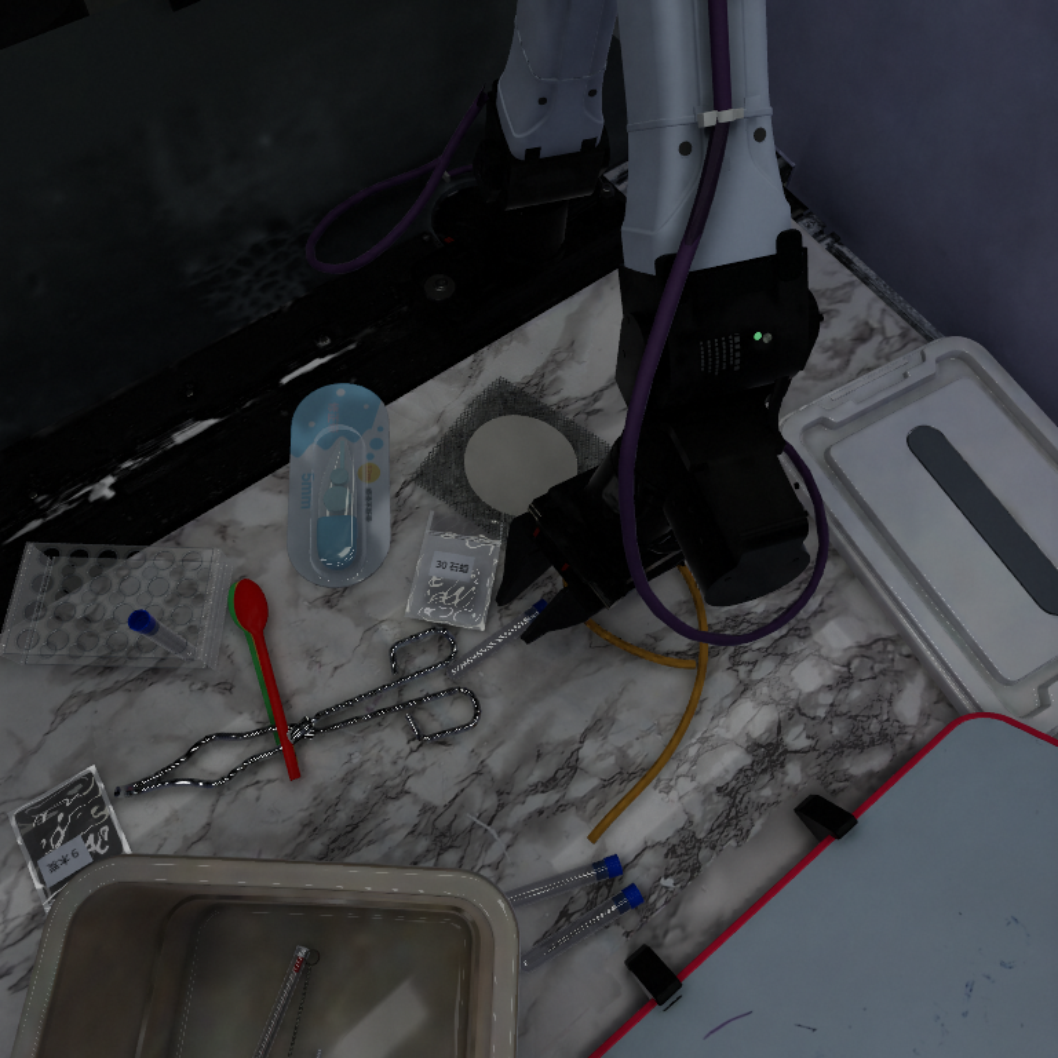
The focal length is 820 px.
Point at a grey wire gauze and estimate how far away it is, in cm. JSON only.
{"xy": [496, 473], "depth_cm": 61.8}
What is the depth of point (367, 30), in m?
0.82
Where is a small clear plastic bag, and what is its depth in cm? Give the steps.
Pixel: (452, 582)
Edges: (417, 562), (494, 577)
Size in the image = √((494 − 417)² + (577 − 562)²) = 78 px
Real size ≈ 5.7 cm
Depth = focal length × real size / size in the image = 820 × 5.7 / 78 = 59.9 cm
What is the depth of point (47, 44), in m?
0.79
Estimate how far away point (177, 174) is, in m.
0.73
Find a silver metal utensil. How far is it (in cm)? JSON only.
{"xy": [309, 732], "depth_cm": 54.1}
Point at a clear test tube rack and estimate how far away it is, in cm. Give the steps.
Pixel: (149, 586)
Edges: (115, 666), (117, 545)
Size in the image = √((117 − 115)² + (666 − 545)²) = 121 px
Real size ≈ 8.2 cm
Depth = focal length × real size / size in the image = 820 × 8.2 / 121 = 55.6 cm
